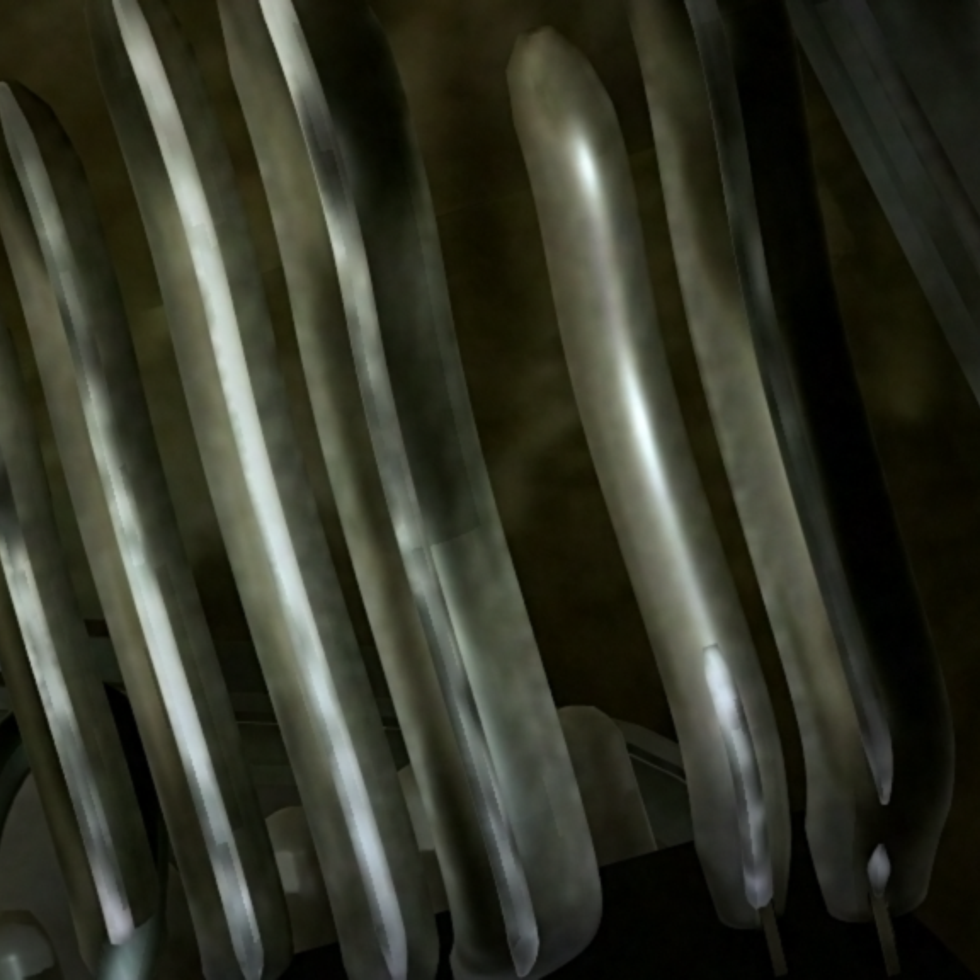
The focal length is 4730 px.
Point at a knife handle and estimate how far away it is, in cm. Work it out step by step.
Position in the image: (387, 871)
Edge pixels: (212, 502), (307, 477)
Size in the image = sqrt((307 - 212)**2 + (502 - 477)**2) = 98 px
Real size ~ 1.2 cm
Distance from the camera = focal length * real size / size in the image = 4730 * 1.2 / 98 = 57.9 cm
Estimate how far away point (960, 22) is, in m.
0.916
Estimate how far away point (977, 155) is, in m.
0.894
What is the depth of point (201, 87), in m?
0.532
